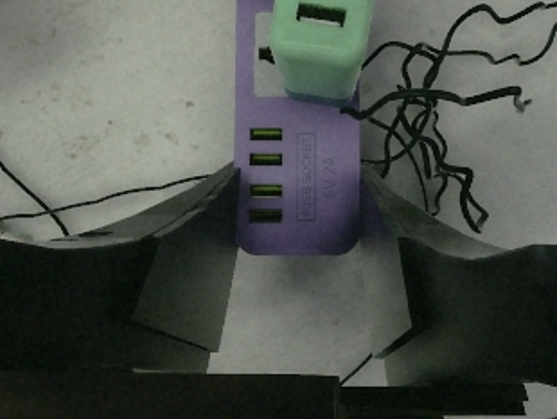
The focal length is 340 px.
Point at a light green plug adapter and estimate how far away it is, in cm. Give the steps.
Location: (308, 44)
Edges: (275, 0), (371, 17)
Span in pixels = sqrt((371 - 275)**2 + (17 - 0)**2) = 97 px
Actual span ~ 2.6 cm
Distance = focal length * actual span / span in pixels = 340 * 2.6 / 97 = 9.1 cm
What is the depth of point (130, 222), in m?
0.082
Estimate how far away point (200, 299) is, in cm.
9.7
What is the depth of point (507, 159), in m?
0.176
